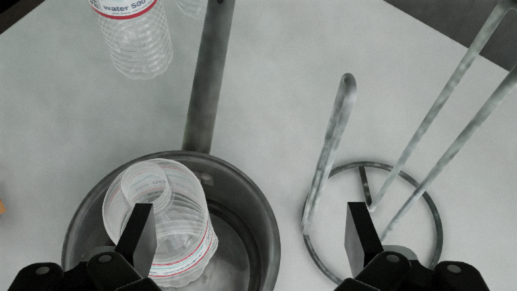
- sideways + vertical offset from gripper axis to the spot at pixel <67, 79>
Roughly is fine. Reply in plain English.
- The gripper should go 19 centimeters to the left and 2 centimeters down.
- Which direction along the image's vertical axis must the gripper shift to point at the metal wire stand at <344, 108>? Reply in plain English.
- Go up.
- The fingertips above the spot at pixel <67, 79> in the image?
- No.
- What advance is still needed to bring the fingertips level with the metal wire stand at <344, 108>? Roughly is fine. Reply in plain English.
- Roughly 4 centimeters.
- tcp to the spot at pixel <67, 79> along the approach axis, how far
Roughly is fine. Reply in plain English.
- It's 31 centimeters.
